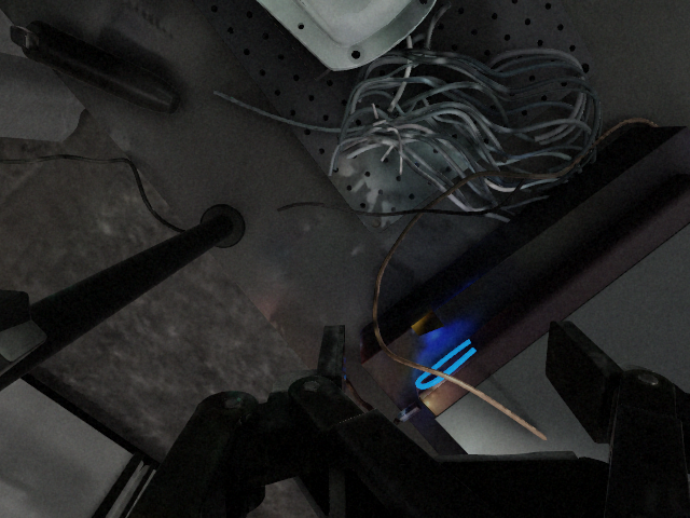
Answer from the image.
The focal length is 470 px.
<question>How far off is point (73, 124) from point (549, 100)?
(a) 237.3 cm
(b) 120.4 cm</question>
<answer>b</answer>
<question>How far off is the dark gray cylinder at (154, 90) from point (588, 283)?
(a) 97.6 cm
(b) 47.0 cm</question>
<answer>b</answer>
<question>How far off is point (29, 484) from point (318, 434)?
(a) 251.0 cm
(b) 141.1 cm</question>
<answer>b</answer>
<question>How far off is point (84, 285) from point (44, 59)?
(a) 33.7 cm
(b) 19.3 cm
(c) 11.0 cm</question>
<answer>a</answer>
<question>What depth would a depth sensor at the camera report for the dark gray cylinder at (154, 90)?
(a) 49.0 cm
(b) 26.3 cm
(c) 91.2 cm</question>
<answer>a</answer>
